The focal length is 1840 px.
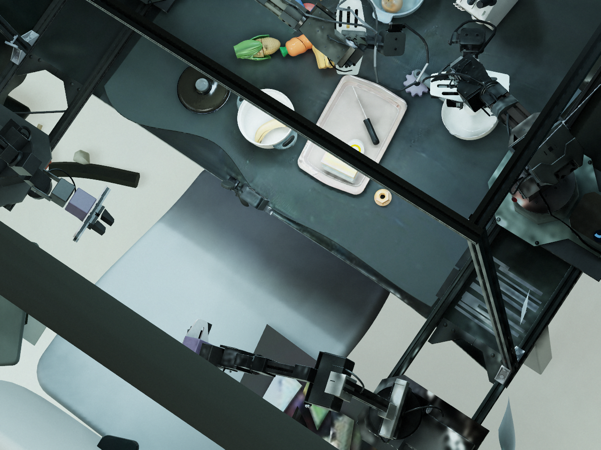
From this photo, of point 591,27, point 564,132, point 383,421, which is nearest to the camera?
point 564,132

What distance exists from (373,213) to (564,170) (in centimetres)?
59.2

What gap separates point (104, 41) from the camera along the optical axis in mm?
3793

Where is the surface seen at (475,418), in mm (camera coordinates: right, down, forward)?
(333, 369, 3497)

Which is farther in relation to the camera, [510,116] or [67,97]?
[67,97]

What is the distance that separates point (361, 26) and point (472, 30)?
223mm

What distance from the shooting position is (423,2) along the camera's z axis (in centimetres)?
370.6

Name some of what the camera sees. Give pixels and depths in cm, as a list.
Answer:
- toy carrot (294,46): 369.0 cm
- toy corn leaf (246,46): 369.5 cm

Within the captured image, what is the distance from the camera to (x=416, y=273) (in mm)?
3592

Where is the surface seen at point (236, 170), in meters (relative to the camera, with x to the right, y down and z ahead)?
(-0.129, -0.110, 3.692)

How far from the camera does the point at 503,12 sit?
11.945 feet

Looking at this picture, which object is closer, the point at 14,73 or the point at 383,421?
the point at 383,421

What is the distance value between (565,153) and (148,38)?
972 millimetres

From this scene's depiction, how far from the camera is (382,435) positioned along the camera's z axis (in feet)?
11.10

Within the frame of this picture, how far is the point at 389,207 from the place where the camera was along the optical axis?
11.900 ft

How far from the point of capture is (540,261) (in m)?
3.56

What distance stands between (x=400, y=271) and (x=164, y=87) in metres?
0.62

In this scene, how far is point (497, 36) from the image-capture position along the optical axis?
144.38 inches
